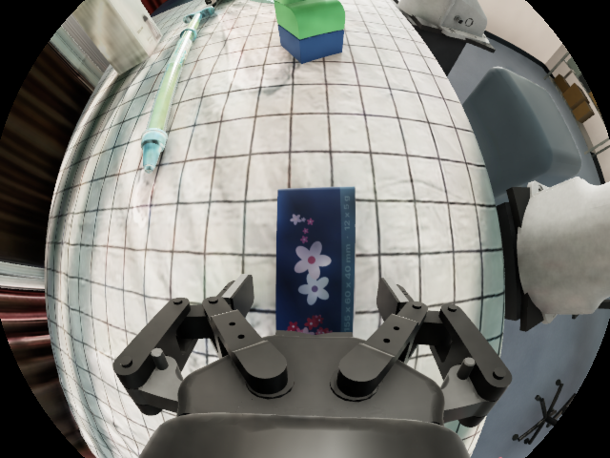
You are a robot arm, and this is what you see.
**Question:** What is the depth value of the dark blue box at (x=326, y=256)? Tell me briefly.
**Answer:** The dark blue box at (x=326, y=256) lies at roughly 13.9cm from the camera.

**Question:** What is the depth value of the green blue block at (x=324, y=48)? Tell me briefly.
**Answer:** The green blue block at (x=324, y=48) lies at roughly 20.6cm from the camera.

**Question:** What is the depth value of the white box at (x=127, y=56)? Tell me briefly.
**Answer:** The white box at (x=127, y=56) lies at roughly 23.0cm from the camera.

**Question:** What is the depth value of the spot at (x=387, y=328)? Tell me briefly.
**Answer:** The spot at (x=387, y=328) lies at roughly 7.1cm from the camera.

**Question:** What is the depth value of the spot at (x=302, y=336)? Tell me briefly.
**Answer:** The spot at (x=302, y=336) lies at roughly 7.9cm from the camera.

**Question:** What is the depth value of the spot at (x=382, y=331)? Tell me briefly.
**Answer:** The spot at (x=382, y=331) lies at roughly 7.0cm from the camera.

